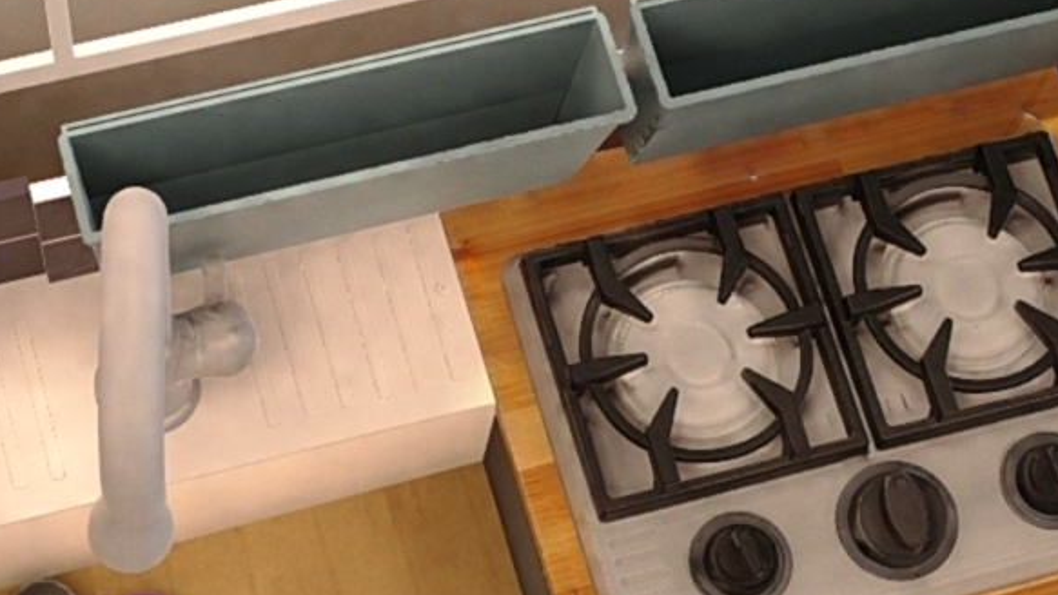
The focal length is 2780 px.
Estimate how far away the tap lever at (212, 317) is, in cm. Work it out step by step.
Physical size ~ 2.7 cm
Opposite edges: (190, 322), (246, 310)
Size in pixels = sqrt((246 - 190)**2 + (322 - 310)**2) = 57 px
Distance = focal length * physical size / size in pixels = 2780 * 2.7 / 57 = 131.7 cm
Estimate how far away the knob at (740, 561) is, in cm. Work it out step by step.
Physical size ~ 3.6 cm
Opposite edges: (702, 561), (780, 561)
Size in pixels = 780 - 702 = 78 px
Distance = focal length * physical size / size in pixels = 2780 * 3.6 / 78 = 128.3 cm
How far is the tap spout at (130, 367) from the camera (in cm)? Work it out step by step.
Physical size ~ 15.9 cm
Opposite edges: (130, 189), (130, 573)
Size in pixels = 573 - 189 = 384 px
Distance = focal length * physical size / size in pixels = 2780 * 15.9 / 384 = 115.1 cm
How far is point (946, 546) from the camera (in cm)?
131.7
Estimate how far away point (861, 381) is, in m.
1.334
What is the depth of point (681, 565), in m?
1.305
